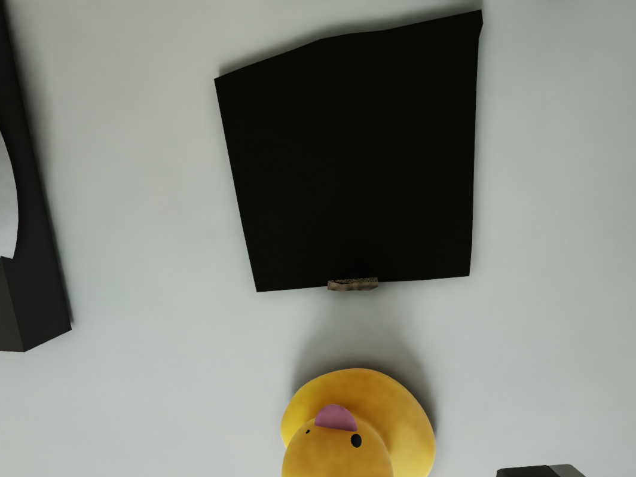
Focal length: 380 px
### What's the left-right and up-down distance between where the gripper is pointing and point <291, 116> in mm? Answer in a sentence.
To line the gripper up with point <291, 116>, it should move 18 mm left and 113 mm up.

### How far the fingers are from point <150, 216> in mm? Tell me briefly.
The distance separating point <150, 216> from the fingertips is 157 mm.

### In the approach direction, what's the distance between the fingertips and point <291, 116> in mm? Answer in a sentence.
The fingertips would come level with point <291, 116> after a forward move of 69 mm.

